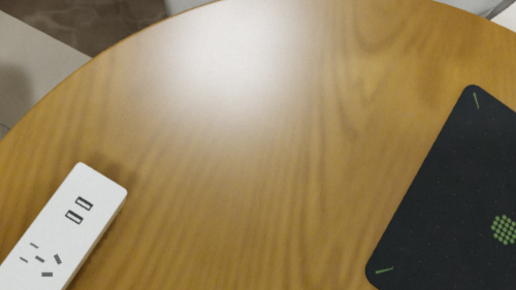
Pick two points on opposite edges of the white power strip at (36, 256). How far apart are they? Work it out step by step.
Real size ≈ 5.1 cm
Edge pixels: (17, 243), (72, 280)
Apparent size = sqrt((72 - 17)^2 + (280 - 243)^2) = 66 px
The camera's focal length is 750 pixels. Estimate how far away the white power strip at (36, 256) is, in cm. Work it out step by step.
Distance from the camera = focal length * real size / apparent size = 750 * 5.1 / 66 = 58.0 cm
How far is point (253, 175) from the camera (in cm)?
68.2
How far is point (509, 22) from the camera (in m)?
1.85
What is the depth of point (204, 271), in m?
0.63
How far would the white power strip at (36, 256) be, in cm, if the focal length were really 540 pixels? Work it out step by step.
Distance from the camera = focal length * real size / apparent size = 540 * 5.1 / 66 = 41.7 cm
